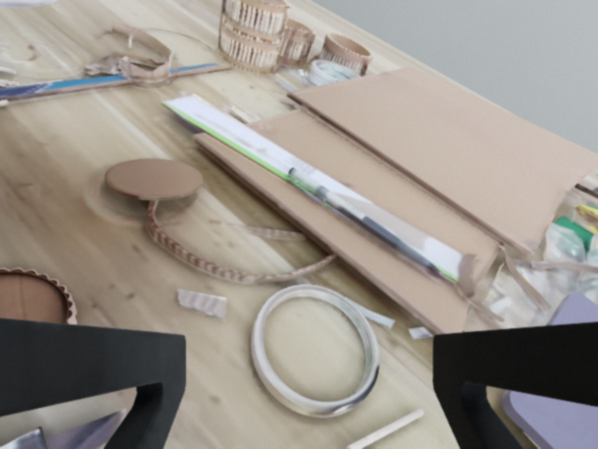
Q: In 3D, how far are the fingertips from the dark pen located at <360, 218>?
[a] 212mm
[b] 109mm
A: [a]
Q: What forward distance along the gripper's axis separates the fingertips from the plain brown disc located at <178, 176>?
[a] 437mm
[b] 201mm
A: [b]
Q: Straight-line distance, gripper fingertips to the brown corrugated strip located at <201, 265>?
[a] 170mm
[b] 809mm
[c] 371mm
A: [a]
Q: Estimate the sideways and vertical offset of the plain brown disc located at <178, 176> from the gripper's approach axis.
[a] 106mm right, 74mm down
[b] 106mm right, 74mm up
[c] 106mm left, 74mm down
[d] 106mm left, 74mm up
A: [d]
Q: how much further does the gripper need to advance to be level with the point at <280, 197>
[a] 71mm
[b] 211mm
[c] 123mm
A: [b]
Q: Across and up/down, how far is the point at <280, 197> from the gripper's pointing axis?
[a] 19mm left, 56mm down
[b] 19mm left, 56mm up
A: [b]
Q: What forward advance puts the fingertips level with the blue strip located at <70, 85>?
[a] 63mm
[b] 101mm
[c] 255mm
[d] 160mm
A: [c]
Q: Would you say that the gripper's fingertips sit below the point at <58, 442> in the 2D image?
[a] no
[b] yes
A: [a]
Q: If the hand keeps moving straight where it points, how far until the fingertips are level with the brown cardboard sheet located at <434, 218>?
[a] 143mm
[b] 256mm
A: [b]
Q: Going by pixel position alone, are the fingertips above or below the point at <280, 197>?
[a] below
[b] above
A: [a]
